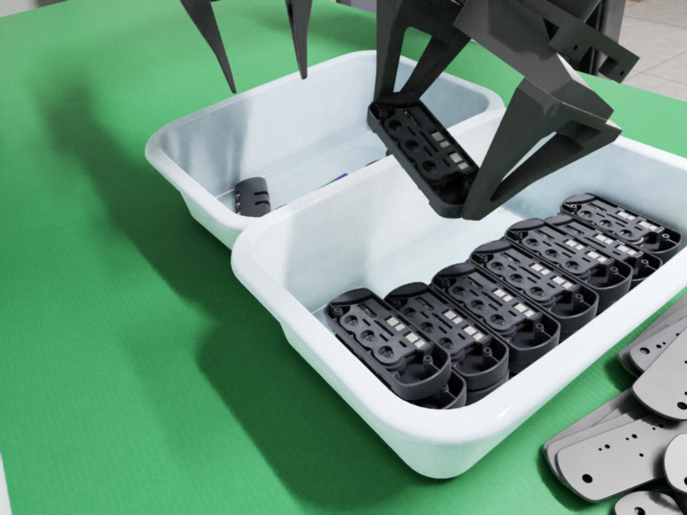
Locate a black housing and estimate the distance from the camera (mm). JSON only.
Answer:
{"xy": [428, 157], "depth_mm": 299}

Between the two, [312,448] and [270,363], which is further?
[270,363]

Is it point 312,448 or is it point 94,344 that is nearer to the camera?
point 312,448

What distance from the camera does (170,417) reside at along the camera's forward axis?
1.189ft

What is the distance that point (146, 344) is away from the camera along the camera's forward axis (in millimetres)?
418

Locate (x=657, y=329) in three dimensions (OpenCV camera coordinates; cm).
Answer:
(19.8, 4.5, 35.6)

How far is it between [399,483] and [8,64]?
3.549ft

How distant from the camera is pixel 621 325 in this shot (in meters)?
0.274

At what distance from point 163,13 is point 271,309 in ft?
3.576

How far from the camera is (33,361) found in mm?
418

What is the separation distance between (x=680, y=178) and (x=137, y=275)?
0.421 m

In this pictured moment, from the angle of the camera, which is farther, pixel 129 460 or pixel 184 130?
pixel 184 130

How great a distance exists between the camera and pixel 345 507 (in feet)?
0.990

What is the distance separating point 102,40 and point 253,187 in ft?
2.454

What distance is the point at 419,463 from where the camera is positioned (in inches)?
11.51

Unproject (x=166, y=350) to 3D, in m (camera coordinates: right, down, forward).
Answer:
(-0.129, 0.067, 0.411)

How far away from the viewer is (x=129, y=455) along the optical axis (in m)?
0.344

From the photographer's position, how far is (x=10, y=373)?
0.411 meters
